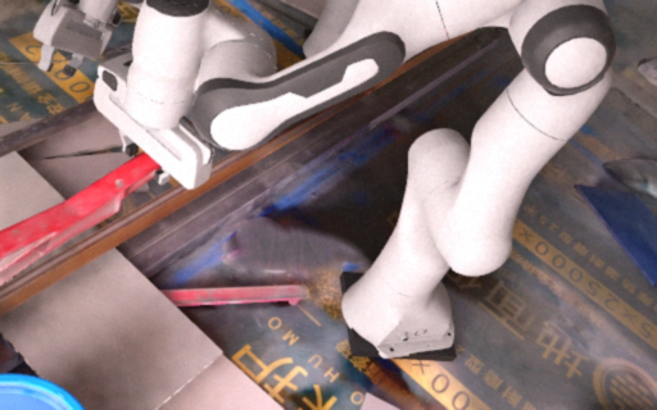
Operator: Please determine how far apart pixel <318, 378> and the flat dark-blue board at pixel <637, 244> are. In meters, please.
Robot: 0.9 meters
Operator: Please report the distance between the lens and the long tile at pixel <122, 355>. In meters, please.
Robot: 1.1 meters
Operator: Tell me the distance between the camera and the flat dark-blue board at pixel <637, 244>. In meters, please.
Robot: 1.7 meters
